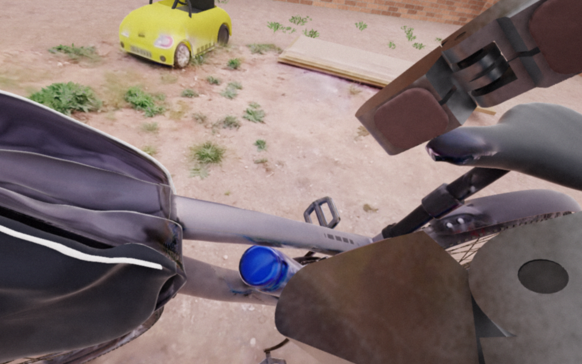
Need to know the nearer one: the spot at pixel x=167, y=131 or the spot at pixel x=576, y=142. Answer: The spot at pixel x=576, y=142, by the look of it.
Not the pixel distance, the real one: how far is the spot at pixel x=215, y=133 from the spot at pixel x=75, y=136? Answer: Somewhere around 1.29 meters.
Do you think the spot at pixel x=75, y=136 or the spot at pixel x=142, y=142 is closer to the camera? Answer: Should be the spot at pixel x=75, y=136.
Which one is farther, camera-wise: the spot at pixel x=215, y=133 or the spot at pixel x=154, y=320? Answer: It's the spot at pixel x=215, y=133.
